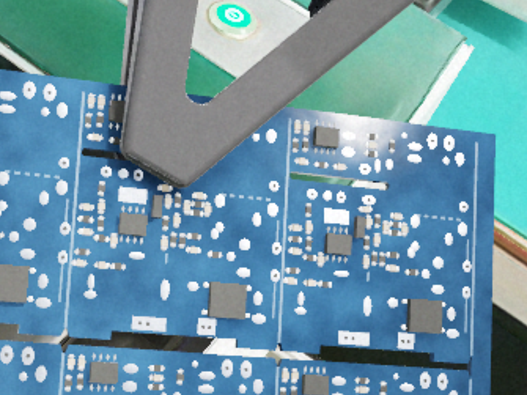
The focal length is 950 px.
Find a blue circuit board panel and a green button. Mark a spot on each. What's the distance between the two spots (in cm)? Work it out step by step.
Blue circuit board panel: at (38, 235), depth ≈ 17.7 cm
Green button: at (230, 18), depth ≈ 41.0 cm
Offset in the image plane ≈ 10.5 cm
Depth offset = 41.0 − 17.7 = 23.3 cm
Distance = √(offset in the image plane² + depth offset²) = √(10.5² + 23.3²) = 25.6 cm
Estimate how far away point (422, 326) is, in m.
0.192
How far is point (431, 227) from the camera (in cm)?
19.7
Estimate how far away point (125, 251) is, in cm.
18.1
